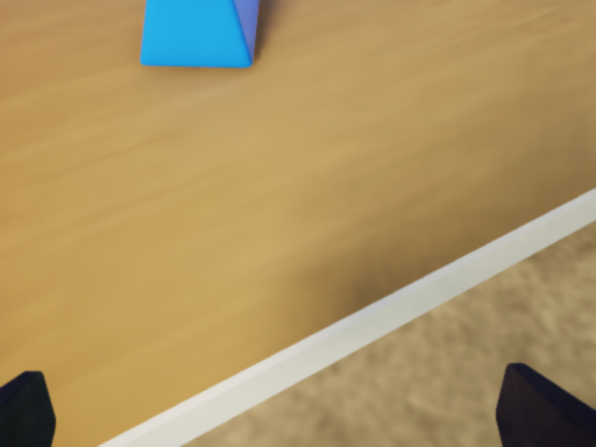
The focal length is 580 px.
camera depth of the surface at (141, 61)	0.307 meters
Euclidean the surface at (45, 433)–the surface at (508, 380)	0.085 meters
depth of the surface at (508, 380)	0.106 meters
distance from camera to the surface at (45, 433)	0.106 meters
